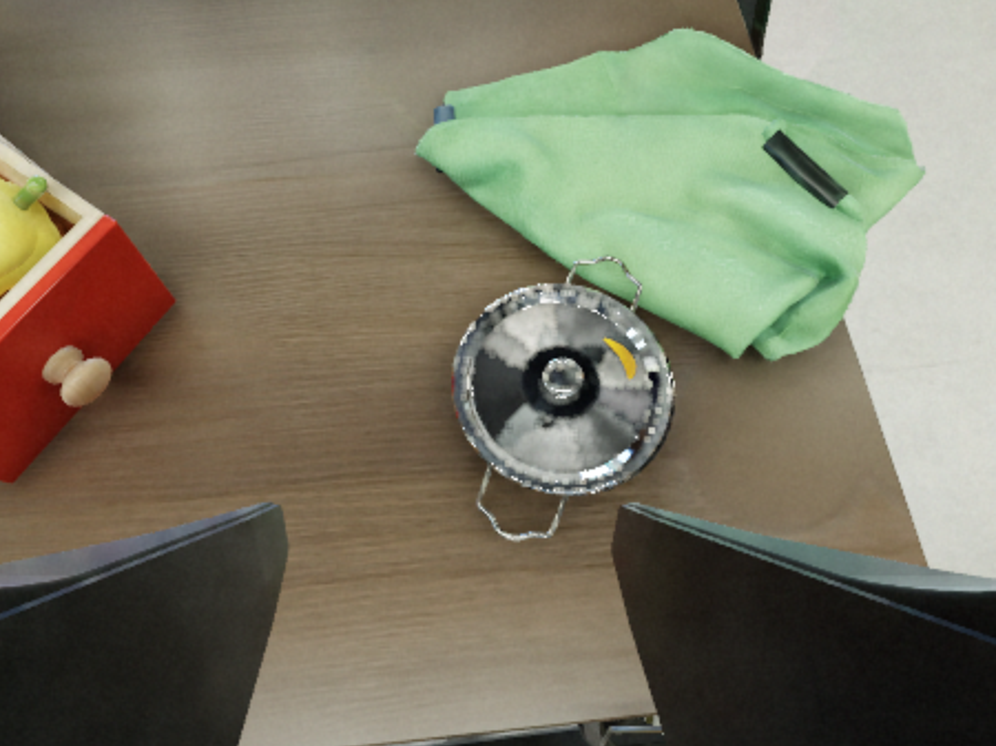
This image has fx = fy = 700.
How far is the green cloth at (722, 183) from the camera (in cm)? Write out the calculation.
True size: about 21.3 cm
Endpoints: (522, 75), (865, 260)
Apparent size = sqrt((865 - 522)^2 + (260 - 75)^2) = 390 px
Depth = focal length * true size / apparent size = 700 * 21.3 / 390 = 38.2 cm
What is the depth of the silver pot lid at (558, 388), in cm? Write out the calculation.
True size: about 9.7 cm
Endpoints: (452, 388), (670, 388)
Apparent size = 670 - 452 = 218 px
Depth = focal length * true size / apparent size = 700 * 9.7 / 218 = 31.1 cm
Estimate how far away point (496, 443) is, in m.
0.31
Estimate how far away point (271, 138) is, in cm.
40.8
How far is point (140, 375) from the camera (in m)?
0.35
